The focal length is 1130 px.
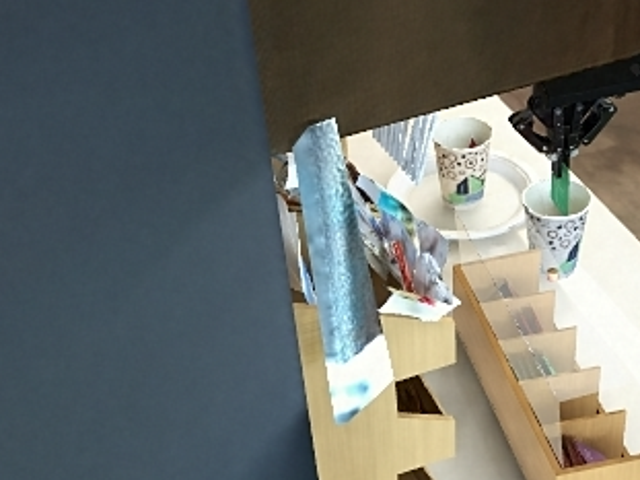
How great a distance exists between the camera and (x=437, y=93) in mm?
751

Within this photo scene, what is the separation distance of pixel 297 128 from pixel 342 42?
0.204 ft

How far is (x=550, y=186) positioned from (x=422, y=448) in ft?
1.762

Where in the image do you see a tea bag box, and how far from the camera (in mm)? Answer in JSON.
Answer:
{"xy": [534, 293], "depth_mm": 1225}

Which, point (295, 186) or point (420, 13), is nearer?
point (420, 13)

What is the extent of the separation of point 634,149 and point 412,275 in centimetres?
244.9

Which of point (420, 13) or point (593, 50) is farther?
point (593, 50)

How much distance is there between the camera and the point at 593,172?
3224 millimetres

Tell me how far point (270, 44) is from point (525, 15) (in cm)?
16.9

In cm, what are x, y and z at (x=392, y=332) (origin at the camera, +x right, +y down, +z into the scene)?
(6.4, 8.3, 101.7)

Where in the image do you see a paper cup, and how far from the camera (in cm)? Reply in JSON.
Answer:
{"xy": [457, 163], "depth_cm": 162.4}

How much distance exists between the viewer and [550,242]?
1.499 m

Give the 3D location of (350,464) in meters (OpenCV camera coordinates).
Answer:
(0.030, 0.219, 1.101)

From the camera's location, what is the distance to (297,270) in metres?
1.065

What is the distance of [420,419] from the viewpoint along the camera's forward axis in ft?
3.600

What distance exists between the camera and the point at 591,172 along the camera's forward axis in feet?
10.579

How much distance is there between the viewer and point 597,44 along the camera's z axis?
77.2cm

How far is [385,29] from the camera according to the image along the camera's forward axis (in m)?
0.711
